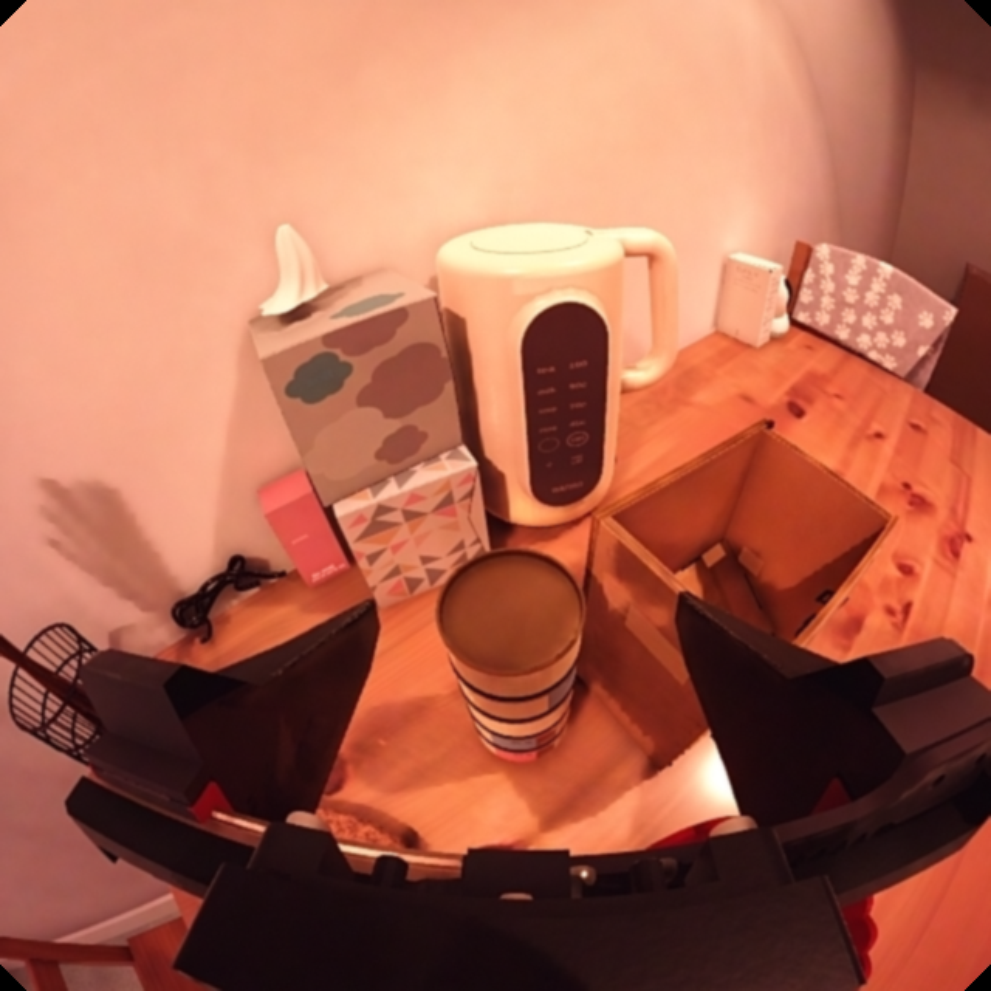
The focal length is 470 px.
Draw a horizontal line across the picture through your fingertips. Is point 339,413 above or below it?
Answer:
above
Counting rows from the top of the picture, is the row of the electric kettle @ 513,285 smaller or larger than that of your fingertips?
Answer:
smaller
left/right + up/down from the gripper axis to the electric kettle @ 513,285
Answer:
left by 1.1 cm, up by 11.4 cm
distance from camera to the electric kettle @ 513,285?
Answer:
28.2 cm
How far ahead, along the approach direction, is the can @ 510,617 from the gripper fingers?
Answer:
6.4 cm
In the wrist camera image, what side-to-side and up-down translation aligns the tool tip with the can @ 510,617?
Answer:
left by 0.7 cm, down by 4.2 cm
